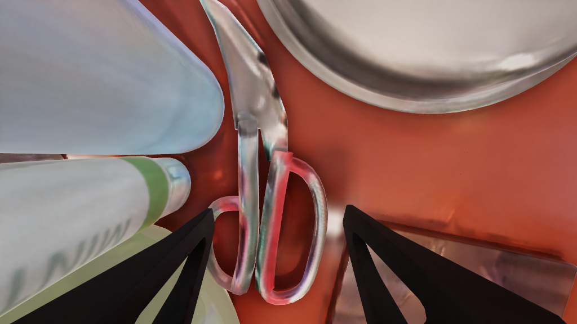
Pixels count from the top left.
Seen from the camera, the surface at column 200, row 266 lies at a depth of 0.09 meters.
The z-distance from the camera to the surface at column 412, row 288 is 0.06 meters.
Relative to the camera, the surface at column 377, row 295 sits at a depth of 0.09 meters.
The camera sees the surface at column 165, row 106 at a depth of 0.08 meters.
From where the picture was taken, the surface at column 83, row 143 is about 0.06 meters away.
